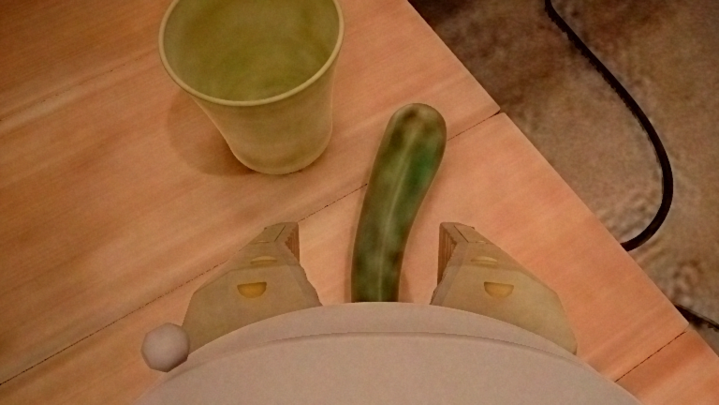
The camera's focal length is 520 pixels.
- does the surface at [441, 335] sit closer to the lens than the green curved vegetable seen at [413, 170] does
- yes
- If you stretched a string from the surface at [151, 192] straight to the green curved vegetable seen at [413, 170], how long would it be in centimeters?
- 14.4 cm
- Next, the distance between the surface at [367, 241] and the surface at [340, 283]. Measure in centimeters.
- 3.1 cm
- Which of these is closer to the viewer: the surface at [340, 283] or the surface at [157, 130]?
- the surface at [340, 283]
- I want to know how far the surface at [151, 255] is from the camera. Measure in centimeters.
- 27.0 cm
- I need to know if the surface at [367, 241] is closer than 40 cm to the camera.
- yes
